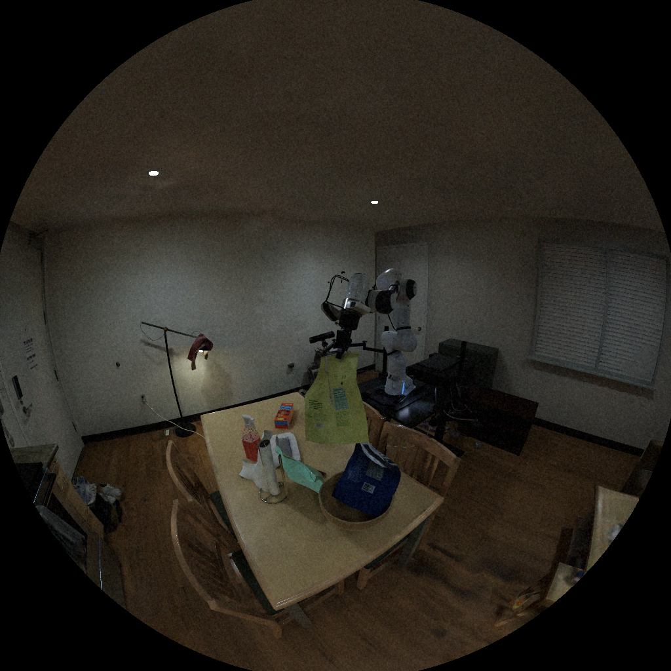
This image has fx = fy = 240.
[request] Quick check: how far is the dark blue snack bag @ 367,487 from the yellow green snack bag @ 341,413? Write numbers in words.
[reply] Two hundred ninety-four millimetres
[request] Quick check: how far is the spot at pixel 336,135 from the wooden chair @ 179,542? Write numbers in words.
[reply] One thousand nine hundred fifteen millimetres
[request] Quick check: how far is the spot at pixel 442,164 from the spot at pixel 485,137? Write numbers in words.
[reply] Four hundred sixty-seven millimetres
